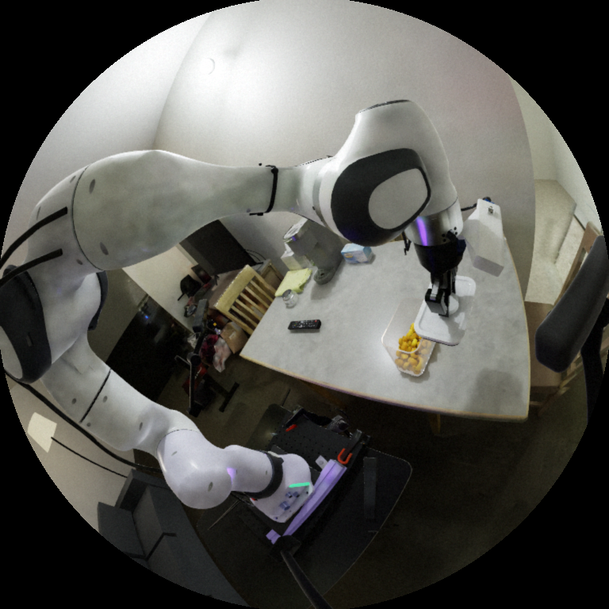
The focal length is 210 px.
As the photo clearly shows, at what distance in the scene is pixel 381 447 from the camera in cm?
99.5

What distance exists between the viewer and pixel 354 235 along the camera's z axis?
0.18 metres

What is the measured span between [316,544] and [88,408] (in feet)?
2.09

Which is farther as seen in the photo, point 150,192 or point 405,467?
point 405,467

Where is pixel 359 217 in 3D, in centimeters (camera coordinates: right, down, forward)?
(4.6, -7.2, 16.2)

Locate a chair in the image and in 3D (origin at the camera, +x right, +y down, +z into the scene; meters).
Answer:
(225, 298), at (-0.566, -0.043, 1.450)

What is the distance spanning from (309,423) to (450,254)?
1.958 feet

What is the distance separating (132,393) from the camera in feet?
0.73

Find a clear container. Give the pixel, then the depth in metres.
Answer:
[404, 312], 0.547 metres

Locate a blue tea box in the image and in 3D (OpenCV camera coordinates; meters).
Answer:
(353,254), at (0.235, -0.238, 0.983)

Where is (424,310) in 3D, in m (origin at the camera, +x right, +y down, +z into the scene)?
(0.240, 0.012, 0.378)

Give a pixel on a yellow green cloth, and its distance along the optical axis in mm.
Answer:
[296, 277], 1216 mm

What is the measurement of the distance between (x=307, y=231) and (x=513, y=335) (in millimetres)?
886

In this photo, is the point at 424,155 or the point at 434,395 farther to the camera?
the point at 434,395

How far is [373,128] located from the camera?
0.14 metres

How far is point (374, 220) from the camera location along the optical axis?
16.3cm

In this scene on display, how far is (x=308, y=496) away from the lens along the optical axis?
1.277 ft

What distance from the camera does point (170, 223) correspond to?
140 mm

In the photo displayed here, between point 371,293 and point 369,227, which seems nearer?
point 369,227

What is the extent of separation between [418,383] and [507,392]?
0.840ft

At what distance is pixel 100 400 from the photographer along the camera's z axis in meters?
0.16
